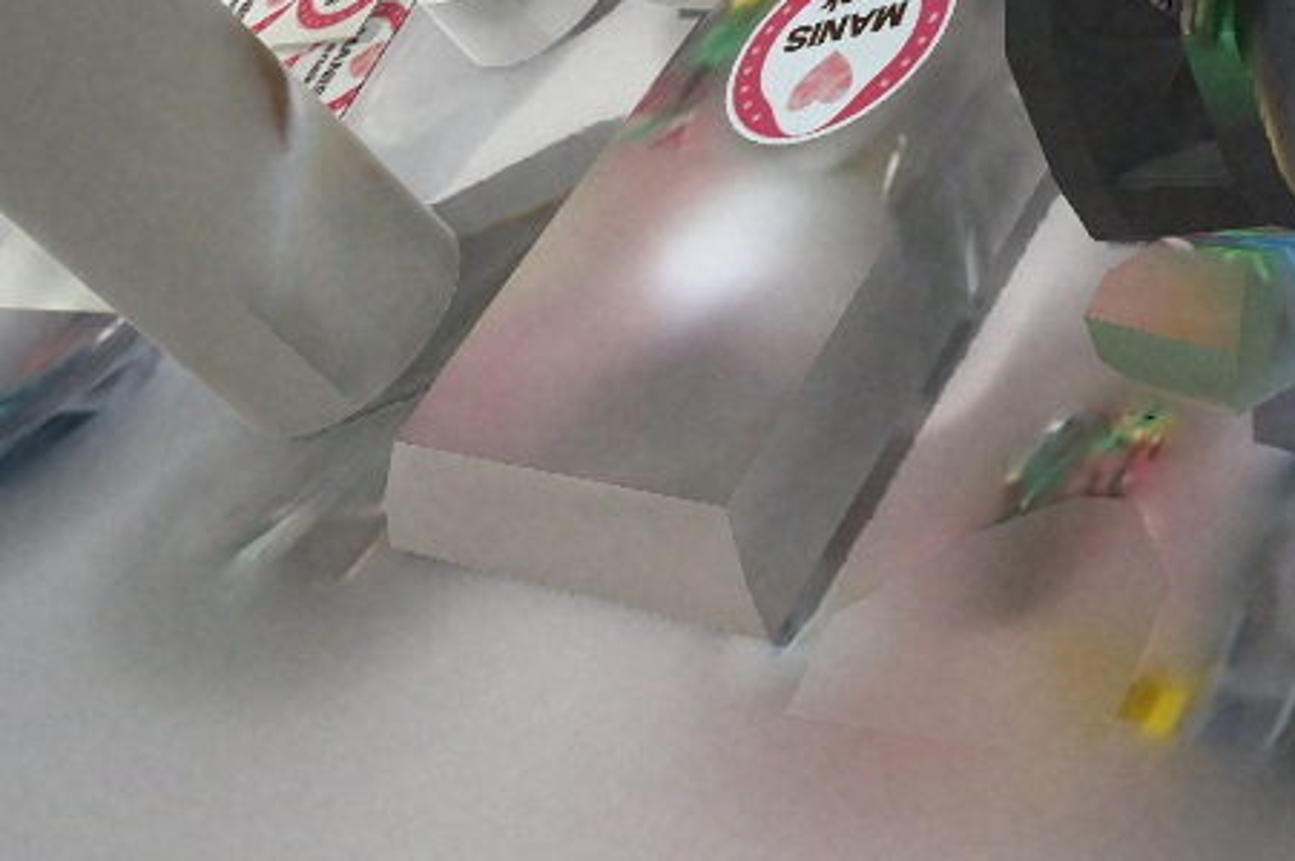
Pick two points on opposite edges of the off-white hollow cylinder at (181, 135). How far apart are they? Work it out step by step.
Actual size ≈ 7.3 cm
Edge pixels: (57, 260), (267, 49)
Size in pixels = √((267 - 57)² + (260 - 49)²) = 298 px
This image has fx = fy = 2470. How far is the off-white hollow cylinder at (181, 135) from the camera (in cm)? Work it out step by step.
Depth = focal length · actual size / size in pixels = 2470 · 7.3 / 298 = 60.5 cm
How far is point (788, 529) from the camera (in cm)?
50.7
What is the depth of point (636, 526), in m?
0.52
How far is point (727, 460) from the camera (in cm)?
50.6
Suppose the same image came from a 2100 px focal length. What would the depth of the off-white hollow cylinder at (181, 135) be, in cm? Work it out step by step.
Depth = focal length · actual size / size in pixels = 2100 · 7.3 / 298 = 51.4 cm
